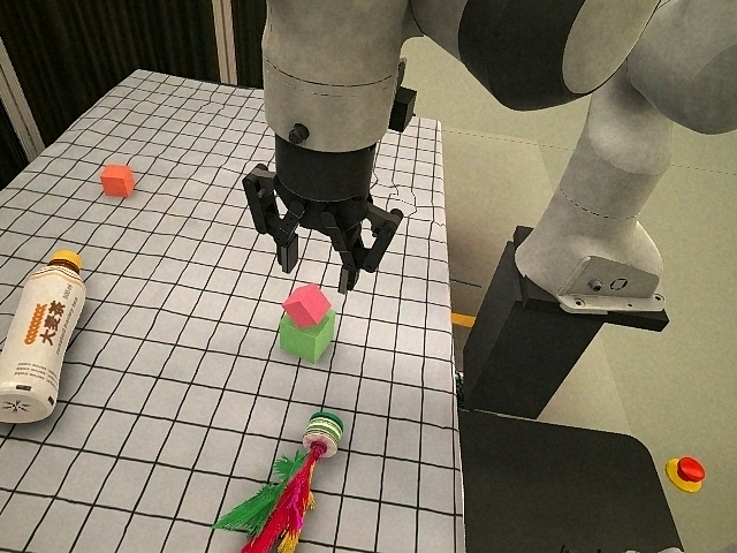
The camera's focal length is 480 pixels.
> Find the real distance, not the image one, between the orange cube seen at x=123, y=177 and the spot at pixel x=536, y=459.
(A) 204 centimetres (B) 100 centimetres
(B)
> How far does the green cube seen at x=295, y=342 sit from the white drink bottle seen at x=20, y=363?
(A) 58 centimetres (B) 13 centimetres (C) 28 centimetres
(C)
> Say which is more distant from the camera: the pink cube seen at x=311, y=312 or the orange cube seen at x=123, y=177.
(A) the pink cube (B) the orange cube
(B)
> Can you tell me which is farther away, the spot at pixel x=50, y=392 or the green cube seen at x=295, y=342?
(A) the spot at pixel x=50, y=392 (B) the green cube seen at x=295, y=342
(B)
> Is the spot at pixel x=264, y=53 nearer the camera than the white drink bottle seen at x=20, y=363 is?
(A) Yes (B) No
(A)
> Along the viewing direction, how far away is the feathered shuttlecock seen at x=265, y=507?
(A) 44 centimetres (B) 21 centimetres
(A)
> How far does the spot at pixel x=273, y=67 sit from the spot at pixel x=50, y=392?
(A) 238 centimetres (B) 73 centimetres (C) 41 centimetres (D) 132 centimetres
(C)
